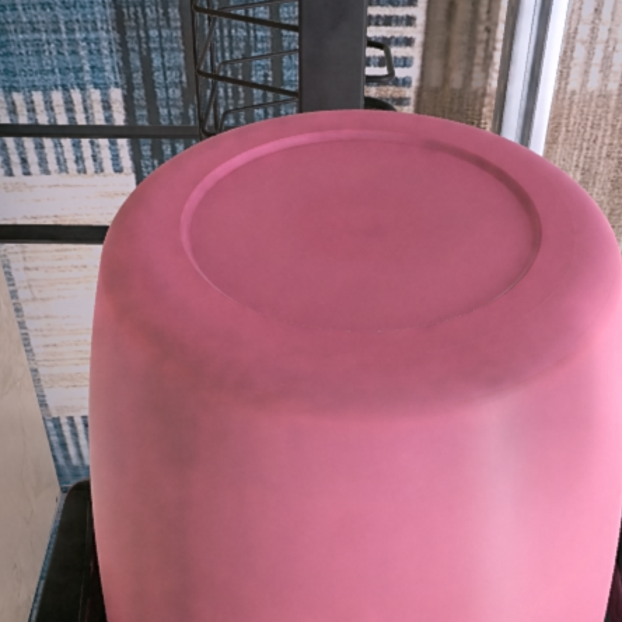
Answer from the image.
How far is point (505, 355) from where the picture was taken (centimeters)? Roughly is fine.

~9 centimeters.

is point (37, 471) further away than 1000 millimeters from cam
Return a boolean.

False

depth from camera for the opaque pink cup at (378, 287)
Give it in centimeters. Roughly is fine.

~9 centimeters.

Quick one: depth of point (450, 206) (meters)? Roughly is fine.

~0.11 meters.

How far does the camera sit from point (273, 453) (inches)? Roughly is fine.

~3 inches.

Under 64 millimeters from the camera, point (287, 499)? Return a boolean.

False

